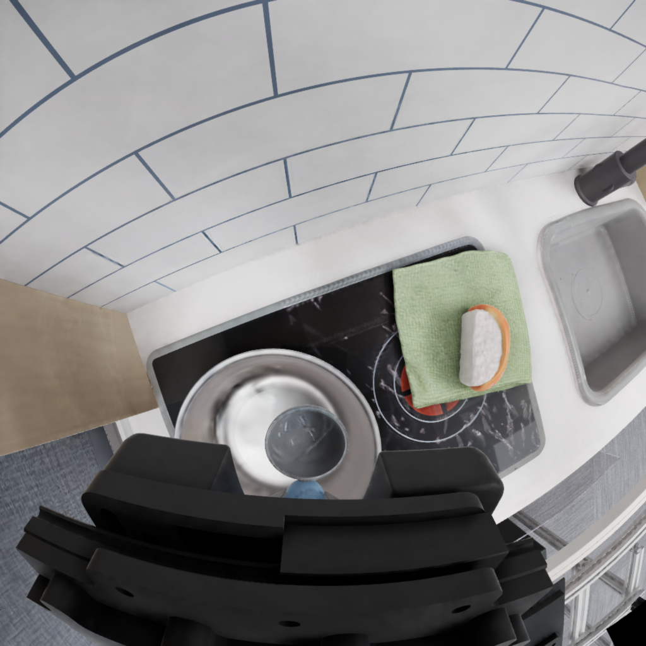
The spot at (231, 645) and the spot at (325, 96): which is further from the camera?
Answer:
spot at (325, 96)
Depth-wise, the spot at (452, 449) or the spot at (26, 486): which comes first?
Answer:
spot at (452, 449)
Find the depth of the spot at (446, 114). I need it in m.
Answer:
0.122
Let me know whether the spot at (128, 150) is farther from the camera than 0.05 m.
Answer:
Yes.
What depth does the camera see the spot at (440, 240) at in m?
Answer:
0.237
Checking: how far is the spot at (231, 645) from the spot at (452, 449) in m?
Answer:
0.047
